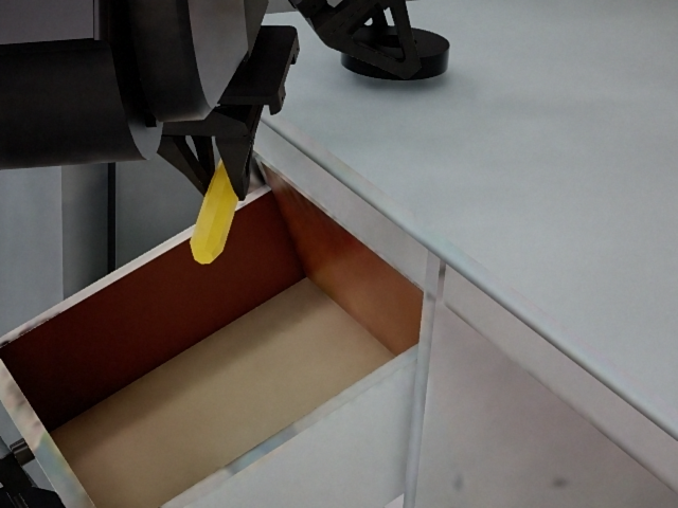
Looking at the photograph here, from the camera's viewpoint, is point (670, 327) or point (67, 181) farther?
point (67, 181)

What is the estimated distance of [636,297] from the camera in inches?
29.88

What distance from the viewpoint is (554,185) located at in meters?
0.89

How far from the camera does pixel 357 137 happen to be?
950 millimetres

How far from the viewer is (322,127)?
3.157 feet

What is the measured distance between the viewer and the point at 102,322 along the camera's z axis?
3.838ft

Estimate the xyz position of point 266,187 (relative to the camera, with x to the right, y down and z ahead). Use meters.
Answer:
(-0.061, -0.056, 1.203)

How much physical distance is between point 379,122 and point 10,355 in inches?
14.80

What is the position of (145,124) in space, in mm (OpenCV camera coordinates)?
(-59, -39, 431)

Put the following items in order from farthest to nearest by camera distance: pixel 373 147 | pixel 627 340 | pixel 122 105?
pixel 373 147
pixel 627 340
pixel 122 105

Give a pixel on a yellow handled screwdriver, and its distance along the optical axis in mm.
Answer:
(224, 206), 832 mm

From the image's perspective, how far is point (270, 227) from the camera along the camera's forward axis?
1213 millimetres

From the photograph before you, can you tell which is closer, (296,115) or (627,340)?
(627,340)

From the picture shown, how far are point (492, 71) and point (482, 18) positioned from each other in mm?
145

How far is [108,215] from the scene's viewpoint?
5.062 ft

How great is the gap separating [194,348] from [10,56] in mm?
846

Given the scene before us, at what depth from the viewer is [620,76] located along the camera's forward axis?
1.10 meters

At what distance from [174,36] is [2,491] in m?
1.06
